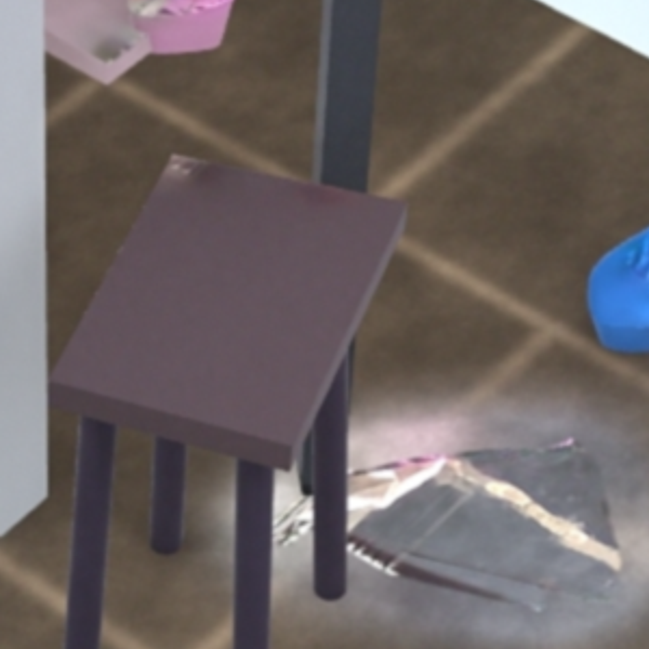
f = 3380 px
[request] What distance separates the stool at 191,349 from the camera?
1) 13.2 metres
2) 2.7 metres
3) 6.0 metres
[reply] 2)
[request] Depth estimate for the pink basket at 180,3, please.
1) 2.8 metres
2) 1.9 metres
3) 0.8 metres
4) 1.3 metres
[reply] 1)
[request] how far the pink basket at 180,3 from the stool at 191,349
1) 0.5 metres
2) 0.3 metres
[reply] 2)
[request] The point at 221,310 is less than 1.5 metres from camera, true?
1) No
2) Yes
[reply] 1)
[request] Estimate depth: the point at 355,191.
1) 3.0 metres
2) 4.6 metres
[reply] 1)
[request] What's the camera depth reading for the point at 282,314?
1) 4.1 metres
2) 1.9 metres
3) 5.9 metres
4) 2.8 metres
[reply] 4)
